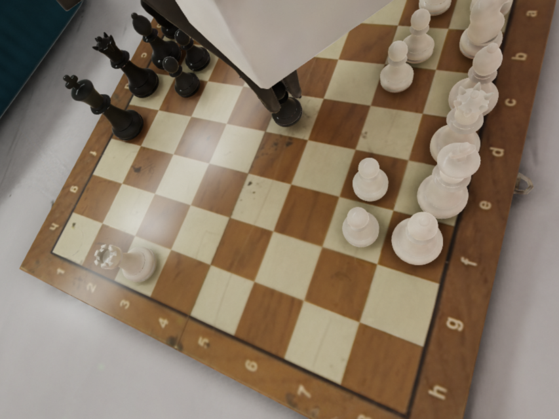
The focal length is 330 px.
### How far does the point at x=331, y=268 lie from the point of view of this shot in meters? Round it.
0.15

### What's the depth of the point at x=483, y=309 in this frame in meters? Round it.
0.13

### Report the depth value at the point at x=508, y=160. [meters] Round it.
0.14

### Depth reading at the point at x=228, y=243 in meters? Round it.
0.17

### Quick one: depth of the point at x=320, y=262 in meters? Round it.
0.15

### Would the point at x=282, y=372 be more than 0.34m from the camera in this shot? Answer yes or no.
no

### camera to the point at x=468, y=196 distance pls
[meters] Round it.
0.14

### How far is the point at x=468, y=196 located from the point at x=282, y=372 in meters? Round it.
0.11

